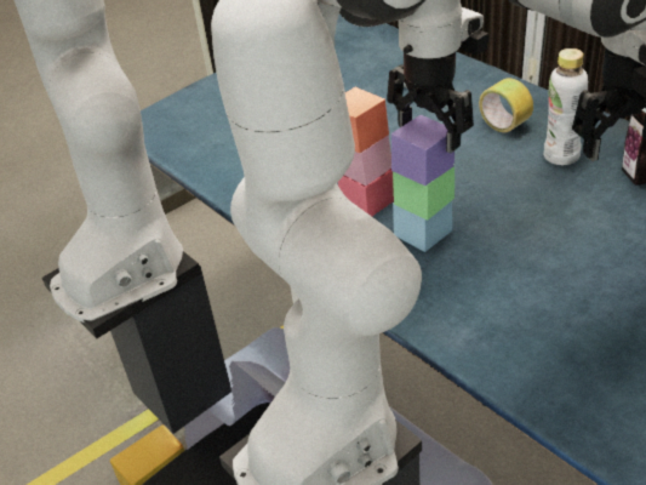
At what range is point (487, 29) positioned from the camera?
2.06m

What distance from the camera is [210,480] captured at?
1.75 meters

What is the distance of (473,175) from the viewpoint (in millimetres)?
1539

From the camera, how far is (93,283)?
1302mm

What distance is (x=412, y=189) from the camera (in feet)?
4.37

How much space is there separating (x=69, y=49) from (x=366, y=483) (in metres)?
0.71

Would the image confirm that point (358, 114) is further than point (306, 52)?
Yes

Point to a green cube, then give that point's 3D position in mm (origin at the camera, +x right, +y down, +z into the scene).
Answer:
[439, 197], at (185, -72, 1341)

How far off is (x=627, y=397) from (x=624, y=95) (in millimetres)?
402

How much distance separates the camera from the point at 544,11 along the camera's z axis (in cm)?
98.7

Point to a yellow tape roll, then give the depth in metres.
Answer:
(504, 121), 1.644 metres

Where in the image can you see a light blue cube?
(440,228)

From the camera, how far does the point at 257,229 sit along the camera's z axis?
88.0 centimetres

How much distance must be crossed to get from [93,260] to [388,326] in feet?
2.08

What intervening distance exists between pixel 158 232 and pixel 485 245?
533 mm

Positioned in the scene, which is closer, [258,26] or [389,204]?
[258,26]

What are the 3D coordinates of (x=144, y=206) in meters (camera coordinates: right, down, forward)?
(-0.275, -0.055, 1.300)

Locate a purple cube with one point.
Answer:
[413,149]

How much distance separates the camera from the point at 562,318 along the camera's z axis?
4.125ft

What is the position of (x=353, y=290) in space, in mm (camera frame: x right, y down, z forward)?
(29, 46, 802)

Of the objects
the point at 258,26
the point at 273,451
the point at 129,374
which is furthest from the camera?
the point at 129,374
